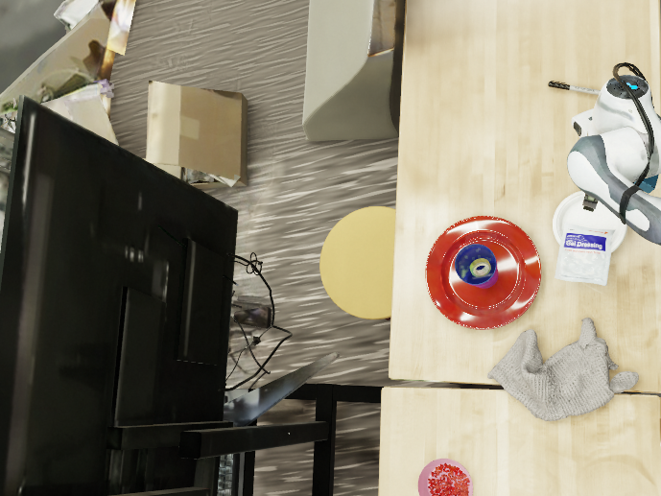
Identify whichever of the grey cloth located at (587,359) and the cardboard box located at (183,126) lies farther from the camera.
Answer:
the cardboard box
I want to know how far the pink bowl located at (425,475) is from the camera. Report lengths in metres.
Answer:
1.75 m
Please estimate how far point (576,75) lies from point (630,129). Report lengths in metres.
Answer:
0.51 m
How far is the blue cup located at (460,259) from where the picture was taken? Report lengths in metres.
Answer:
1.71 m
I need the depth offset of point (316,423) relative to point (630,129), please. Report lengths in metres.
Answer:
1.22 m
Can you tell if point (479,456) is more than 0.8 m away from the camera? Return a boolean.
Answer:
true
